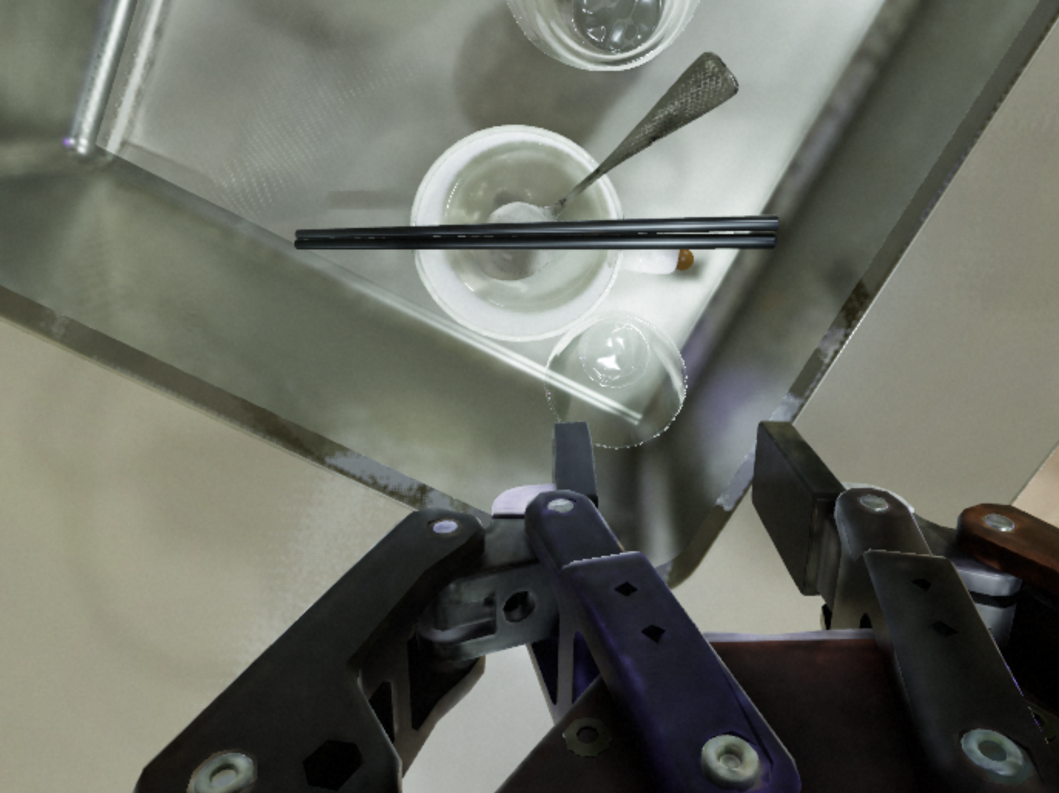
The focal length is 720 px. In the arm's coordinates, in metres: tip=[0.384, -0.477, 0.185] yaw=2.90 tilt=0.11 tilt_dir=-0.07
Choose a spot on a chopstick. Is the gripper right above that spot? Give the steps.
Chopstick: at (700, 227)
Where the gripper would land: (640, 271)
Error right in the image ≈ 0.028 m
Error up in the image ≈ 0.027 m
Image right, in the arm's axes = (cos(yaw), sin(yaw)) = (cos(2.90), sin(2.90)) = (-0.971, 0.239)
Image up, in the arm's axes = (-sin(yaw), cos(yaw)) = (-0.239, -0.971)
Move = error right * image right + error up * image up = 0.028 * (-0.971, 0.239) + 0.027 * (-0.239, -0.971) = (-0.034, -0.020) m
Goal = tip + move = (0.384, -0.477) + (-0.034, -0.020) = (0.350, -0.497) m
Distance to move = sqrt((-0.034)^2 + (-0.020)^2) = 0.039 m
Lined up (within 0.02 m)? 0.039 >= 0.02, so no
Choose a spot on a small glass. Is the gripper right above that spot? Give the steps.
Small glass: at (614, 398)
Where the gripper would land: (640, 271)
Error right in the image ≈ -0.010 m
Error up in the image ≈ -0.087 m
Image right, in the arm's axes = (cos(yaw), sin(yaw)) = (cos(2.90), sin(2.90)) = (-0.971, 0.239)
Image up, in the arm's axes = (-sin(yaw), cos(yaw)) = (-0.239, -0.971)
Move = error right * image right + error up * image up = -0.010 * (-0.971, 0.239) + (-0.087) * (-0.239, -0.971) = (0.031, 0.082) m
Goal = tip + move = (0.384, -0.477) + (0.031, 0.082) = (0.415, -0.395) m
Distance to move = sqrt(0.031^2 + 0.082^2) = 0.088 m
Lined up (within 0.02 m)? 0.088 >= 0.02, so no
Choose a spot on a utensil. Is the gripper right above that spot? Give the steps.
Utensil: at (706, 82)
Where the gripper would land: (640, 271)
Error right in the image ≈ 0.021 m
Error up in the image ≈ 0.092 m
Image right, in the arm's axes = (cos(yaw), sin(yaw)) = (cos(2.90), sin(2.90)) = (-0.971, 0.239)
Image up, in the arm's axes = (-sin(yaw), cos(yaw)) = (-0.239, -0.971)
Move = error right * image right + error up * image up = 0.021 * (-0.971, 0.239) + 0.092 * (-0.239, -0.971) = (-0.042, -0.084) m
Goal = tip + move = (0.384, -0.477) + (-0.042, -0.084) = (0.342, -0.561) m
Distance to move = sqrt((-0.042)^2 + (-0.084)^2) = 0.094 m
Lined up (within 0.02 m)? 0.094 >= 0.02, so no
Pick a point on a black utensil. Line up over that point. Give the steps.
Black utensil: at (540, 244)
Where the gripper would land: (640, 271)
Error right in the image ≈ -0.051 m
Error up in the image ≈ 0.015 m
Image right, in the arm's axes = (cos(yaw), sin(yaw)) = (cos(2.90), sin(2.90)) = (-0.971, 0.239)
Image up, in the arm's axes = (-sin(yaw), cos(yaw)) = (-0.239, -0.971)
Move = error right * image right + error up * image up = -0.051 * (-0.971, 0.239) + 0.015 * (-0.239, -0.971) = (0.046, -0.027) m
Goal = tip + move = (0.384, -0.477) + (0.046, -0.027) = (0.430, -0.504) m
Distance to move = sqrt(0.046^2 + (-0.027)^2) = 0.053 m
Lined up to begin with (within 0.02 m)? 0.053 >= 0.02, so no
